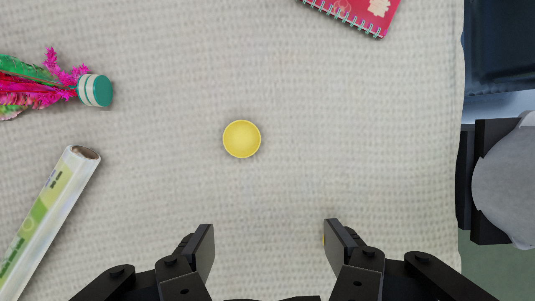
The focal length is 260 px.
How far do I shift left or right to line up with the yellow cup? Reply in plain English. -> I need to move sideways to line up with the yellow cup, and the move is 3.1 cm left.
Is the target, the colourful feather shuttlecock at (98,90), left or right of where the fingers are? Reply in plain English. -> To line up with the colourful feather shuttlecock, the gripper must shift left.
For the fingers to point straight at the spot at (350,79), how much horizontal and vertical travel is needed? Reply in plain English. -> In its own frame, the gripper should go toward the spot at (350,79) by 10.8 cm right and 12.1 cm up.
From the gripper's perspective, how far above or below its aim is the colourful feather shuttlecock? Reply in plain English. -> In gripper coordinates, the vertical delta from the gripper's pointing axis to the colourful feather shuttlecock is 10.3 cm up.
